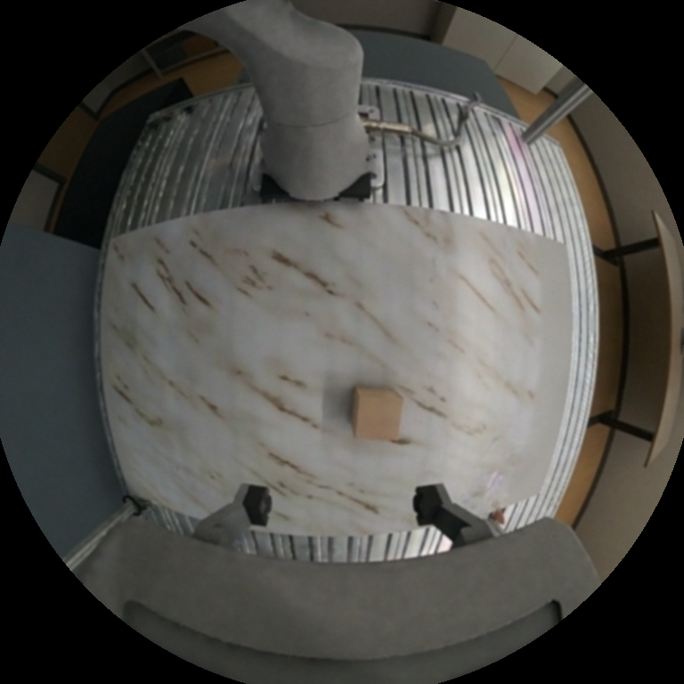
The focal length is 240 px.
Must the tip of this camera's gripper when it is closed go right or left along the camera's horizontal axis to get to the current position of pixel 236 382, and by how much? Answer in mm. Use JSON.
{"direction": "left", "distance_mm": 165}

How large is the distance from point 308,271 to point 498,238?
1.135ft

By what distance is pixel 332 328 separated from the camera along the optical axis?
355mm

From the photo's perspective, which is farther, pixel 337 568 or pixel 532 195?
pixel 532 195

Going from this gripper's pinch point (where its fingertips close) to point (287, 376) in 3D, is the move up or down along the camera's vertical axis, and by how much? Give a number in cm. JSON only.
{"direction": "up", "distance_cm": 3.1}

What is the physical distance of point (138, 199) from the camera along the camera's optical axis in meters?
0.331

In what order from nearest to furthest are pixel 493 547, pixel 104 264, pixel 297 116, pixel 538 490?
pixel 493 547 → pixel 297 116 → pixel 104 264 → pixel 538 490

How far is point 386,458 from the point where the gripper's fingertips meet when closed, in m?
0.286

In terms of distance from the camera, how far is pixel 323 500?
368 mm

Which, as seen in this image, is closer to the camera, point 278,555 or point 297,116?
point 297,116

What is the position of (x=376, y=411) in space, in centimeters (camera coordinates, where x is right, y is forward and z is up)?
(4.4, 30.2, -8.8)

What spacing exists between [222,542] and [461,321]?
0.397 meters

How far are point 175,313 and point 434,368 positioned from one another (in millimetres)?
437

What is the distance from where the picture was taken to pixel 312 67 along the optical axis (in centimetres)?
10.4

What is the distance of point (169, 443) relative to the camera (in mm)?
356

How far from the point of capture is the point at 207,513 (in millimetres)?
365

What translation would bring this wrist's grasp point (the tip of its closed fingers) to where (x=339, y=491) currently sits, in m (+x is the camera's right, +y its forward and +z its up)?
(-0.004, 0.255, -0.175)

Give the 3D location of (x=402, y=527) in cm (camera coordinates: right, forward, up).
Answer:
(11.9, 37.7, -36.7)

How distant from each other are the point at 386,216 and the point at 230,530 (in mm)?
411

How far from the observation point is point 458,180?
350 mm

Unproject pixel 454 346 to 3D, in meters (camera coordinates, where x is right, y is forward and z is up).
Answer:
(0.180, 0.362, -0.006)

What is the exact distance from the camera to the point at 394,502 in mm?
373

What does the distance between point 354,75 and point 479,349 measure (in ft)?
1.350

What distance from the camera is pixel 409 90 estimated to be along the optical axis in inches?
13.28

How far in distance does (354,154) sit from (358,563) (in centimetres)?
38.1

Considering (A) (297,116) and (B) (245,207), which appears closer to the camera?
(A) (297,116)

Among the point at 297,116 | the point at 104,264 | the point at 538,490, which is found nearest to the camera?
the point at 297,116
